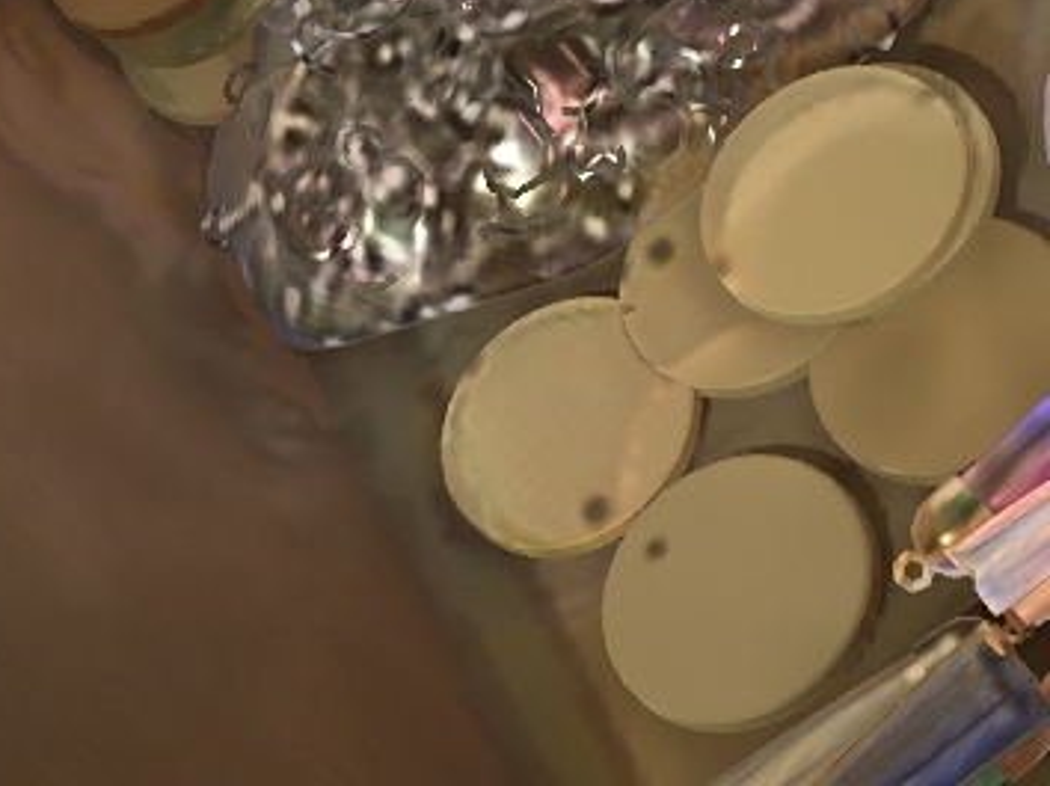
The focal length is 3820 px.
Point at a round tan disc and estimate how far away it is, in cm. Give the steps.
Position in the image: (790, 591)
Opposite edges: (637, 697), (844, 489)
Apparent size = sqrt((844 - 637)^2 + (697 - 489)^2) = 293 px
Actual size ≈ 2.7 cm
Depth = focal length * actual size / apparent size = 3820 * 2.7 / 293 = 35.2 cm
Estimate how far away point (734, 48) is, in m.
0.368
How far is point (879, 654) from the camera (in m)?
0.340
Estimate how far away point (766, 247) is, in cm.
35.8
